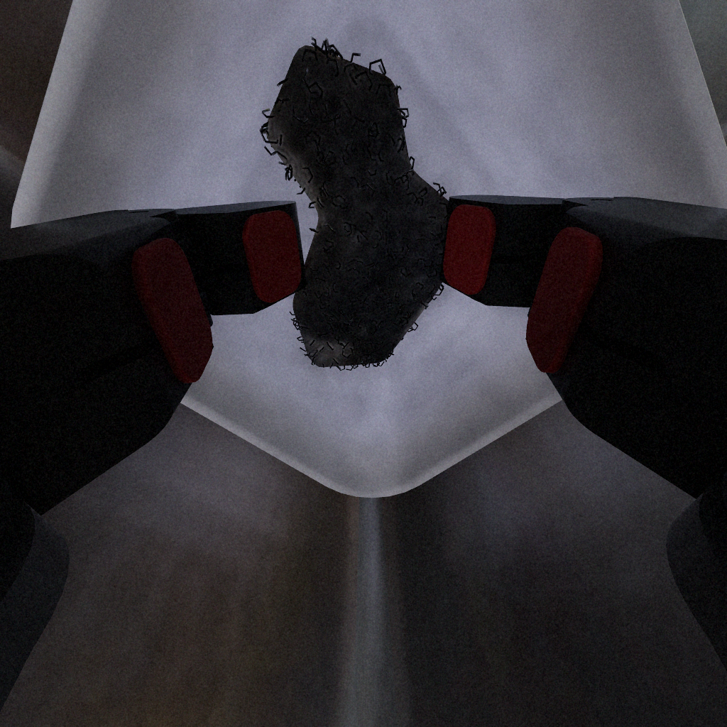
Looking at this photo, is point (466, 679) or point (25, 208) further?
point (466, 679)

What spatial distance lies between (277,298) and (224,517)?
0.339 ft

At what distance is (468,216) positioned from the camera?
0.12 metres

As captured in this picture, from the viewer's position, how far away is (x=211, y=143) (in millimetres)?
118

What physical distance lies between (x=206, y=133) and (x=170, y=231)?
6.3 cm

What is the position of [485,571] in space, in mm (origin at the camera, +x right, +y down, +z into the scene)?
(55, 93, 132)

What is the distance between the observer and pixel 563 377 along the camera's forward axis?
0.233 feet

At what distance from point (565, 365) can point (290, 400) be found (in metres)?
0.12

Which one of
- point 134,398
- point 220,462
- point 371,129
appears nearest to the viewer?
point 134,398

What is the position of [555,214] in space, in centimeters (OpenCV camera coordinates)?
(6.7, -5.2, 10.2)

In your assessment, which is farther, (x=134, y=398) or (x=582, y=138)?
(x=582, y=138)

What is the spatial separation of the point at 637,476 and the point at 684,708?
0.06 metres

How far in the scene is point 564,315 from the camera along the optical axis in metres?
0.07

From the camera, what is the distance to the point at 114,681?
8.7 cm

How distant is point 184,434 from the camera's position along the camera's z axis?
0.14m

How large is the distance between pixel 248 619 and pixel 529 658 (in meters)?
0.11

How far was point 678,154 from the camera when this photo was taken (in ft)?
0.25

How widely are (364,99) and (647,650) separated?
0.21 m

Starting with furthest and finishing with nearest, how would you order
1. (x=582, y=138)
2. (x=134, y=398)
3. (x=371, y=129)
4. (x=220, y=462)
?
(x=220, y=462)
(x=371, y=129)
(x=582, y=138)
(x=134, y=398)

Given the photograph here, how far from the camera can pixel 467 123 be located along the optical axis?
0.472 ft

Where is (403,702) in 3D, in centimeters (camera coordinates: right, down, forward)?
(1.7, 14.5, 12.6)

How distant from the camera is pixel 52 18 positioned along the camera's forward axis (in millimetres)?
142

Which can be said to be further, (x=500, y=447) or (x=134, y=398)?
(x=500, y=447)
